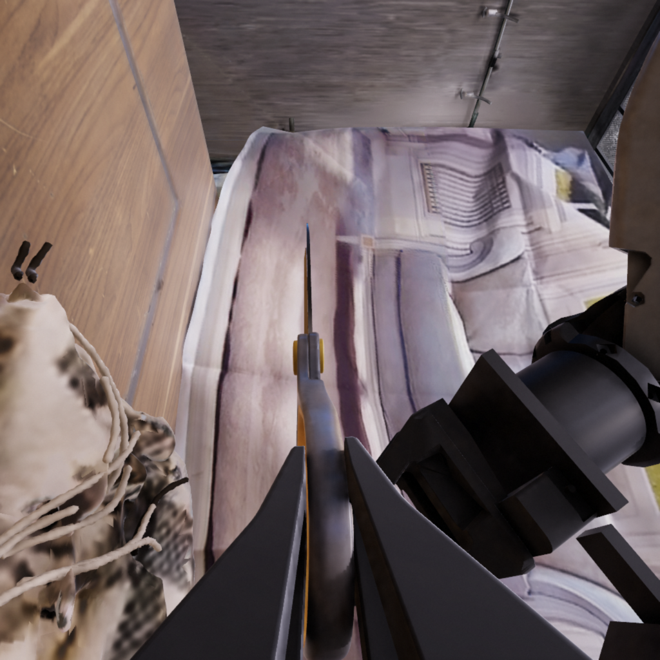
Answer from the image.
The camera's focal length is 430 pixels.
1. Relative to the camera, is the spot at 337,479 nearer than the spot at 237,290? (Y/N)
Y.
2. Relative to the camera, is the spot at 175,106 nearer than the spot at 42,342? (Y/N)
N.
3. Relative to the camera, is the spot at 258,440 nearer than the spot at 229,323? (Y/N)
Y.
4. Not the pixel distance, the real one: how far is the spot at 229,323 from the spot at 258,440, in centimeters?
19.7
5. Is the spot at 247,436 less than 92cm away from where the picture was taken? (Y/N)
Y.
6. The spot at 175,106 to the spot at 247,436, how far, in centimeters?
45.0
